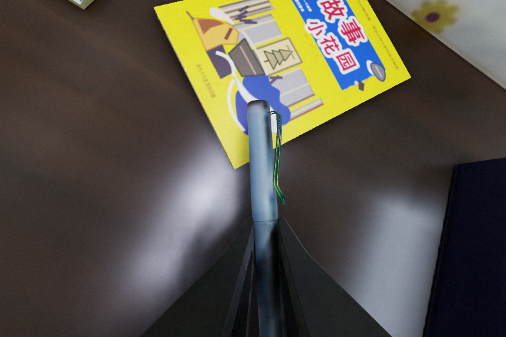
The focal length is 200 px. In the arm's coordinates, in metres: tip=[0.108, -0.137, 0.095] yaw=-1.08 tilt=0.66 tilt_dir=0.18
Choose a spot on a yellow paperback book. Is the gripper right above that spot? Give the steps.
Yellow paperback book: pixel (338, 54)
Where the gripper would land: (264, 225)
Gap right in the image ~ 0.081 m
Gap up in the image ~ 0.144 m
Image right, in the arm's axes = (cos(yaw), sin(yaw)) = (cos(-1.08), sin(-1.08)) = (0.471, -0.882)
Image up, in the arm's axes = (-sin(yaw), cos(yaw)) = (0.882, 0.471)
Move = gap right * image right + gap up * image up = 0.081 * (0.471, -0.882) + 0.144 * (0.882, 0.471) = (0.165, -0.004) m
Target = tip + move = (0.108, -0.137) + (0.165, -0.004) = (0.273, -0.141) m
Length of the move = sqrt(0.165**2 + (-0.004)**2) = 0.165 m
Lined up (within 0.02 m)? 0.165 >= 0.02, so no
